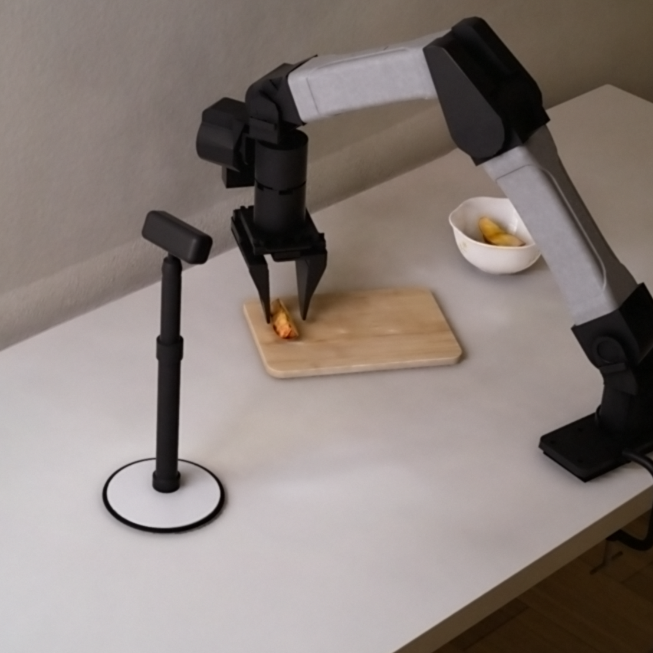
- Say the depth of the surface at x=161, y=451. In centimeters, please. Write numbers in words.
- Two hundred four centimetres.
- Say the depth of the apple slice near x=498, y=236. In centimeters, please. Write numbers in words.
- Two hundred forty-eight centimetres.
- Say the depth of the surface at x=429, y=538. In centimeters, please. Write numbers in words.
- Two hundred four centimetres.
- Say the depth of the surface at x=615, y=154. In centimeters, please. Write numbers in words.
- Two hundred seventy-six centimetres.
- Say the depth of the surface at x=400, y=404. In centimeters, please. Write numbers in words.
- Two hundred twenty-four centimetres.
